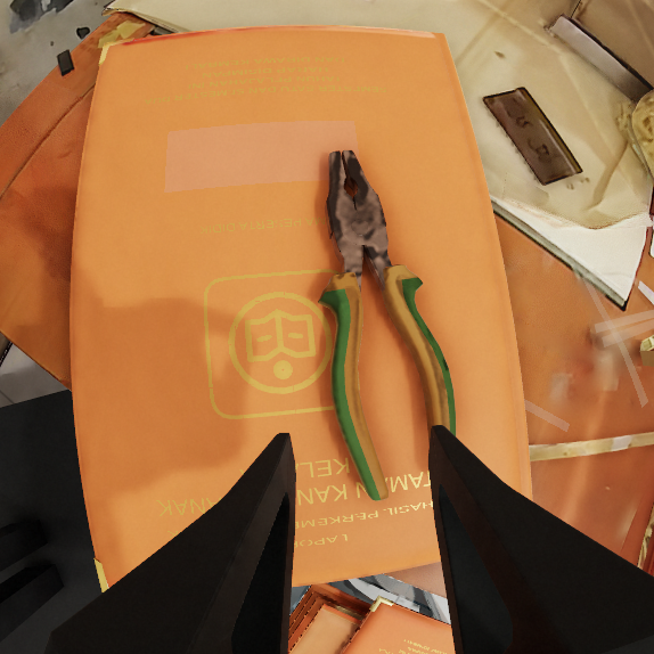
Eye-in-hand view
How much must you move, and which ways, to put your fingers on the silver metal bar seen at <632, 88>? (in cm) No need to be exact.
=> 26cm to the right, 12cm up, 29cm forward
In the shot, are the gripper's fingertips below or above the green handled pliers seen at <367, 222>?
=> Below
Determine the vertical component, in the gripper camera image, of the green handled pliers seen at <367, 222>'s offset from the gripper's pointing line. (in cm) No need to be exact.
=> 2cm up
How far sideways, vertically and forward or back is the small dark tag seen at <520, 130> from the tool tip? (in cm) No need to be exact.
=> 12cm to the right, 7cm up, 22cm forward
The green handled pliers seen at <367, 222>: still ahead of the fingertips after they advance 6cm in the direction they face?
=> Yes
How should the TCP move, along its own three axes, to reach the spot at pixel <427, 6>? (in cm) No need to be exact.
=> 7cm to the right, 17cm up, 30cm forward
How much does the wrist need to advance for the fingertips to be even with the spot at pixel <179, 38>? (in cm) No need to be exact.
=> About 22cm
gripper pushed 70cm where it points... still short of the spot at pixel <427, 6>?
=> No
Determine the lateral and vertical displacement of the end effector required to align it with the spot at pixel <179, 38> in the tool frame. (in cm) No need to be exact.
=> 11cm to the left, 13cm up
